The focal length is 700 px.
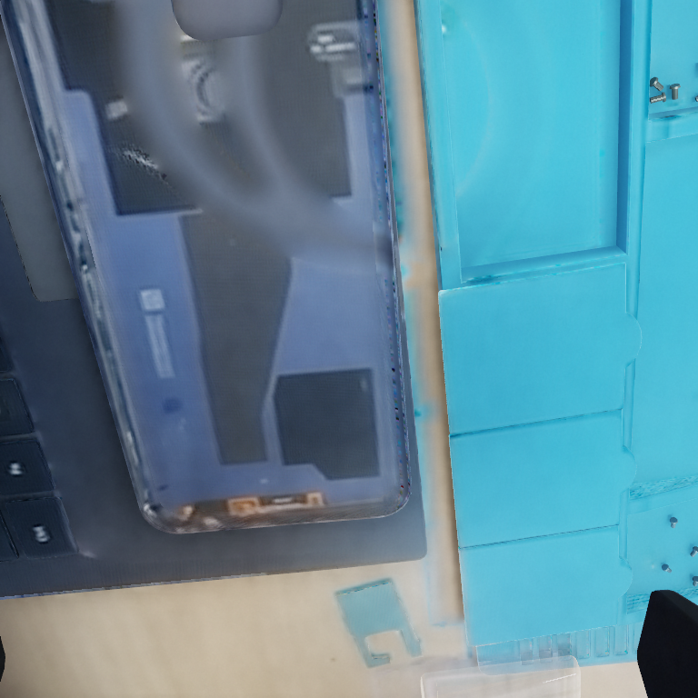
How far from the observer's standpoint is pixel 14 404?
189 millimetres

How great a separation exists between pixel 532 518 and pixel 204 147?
0.139 metres

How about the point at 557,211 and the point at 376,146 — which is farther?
the point at 557,211

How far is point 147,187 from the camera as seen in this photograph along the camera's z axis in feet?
0.533

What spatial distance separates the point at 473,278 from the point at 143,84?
0.295 feet

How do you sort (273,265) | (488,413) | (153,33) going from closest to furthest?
(153,33) → (273,265) → (488,413)

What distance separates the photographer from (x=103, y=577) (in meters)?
0.216

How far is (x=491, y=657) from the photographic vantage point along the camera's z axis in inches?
9.71

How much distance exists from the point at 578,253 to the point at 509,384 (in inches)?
1.53

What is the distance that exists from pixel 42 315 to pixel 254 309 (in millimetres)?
55

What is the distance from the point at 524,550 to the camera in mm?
214

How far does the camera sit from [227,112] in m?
0.155

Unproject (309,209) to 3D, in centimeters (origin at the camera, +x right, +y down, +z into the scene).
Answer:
(-0.9, -3.3, 16.5)

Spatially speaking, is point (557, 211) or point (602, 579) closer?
point (557, 211)

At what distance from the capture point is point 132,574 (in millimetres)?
216

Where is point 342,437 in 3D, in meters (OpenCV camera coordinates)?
(-0.002, 0.024, 0.191)

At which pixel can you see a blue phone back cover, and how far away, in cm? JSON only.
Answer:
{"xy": [286, 244], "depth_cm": 16.8}

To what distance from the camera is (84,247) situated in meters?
0.168
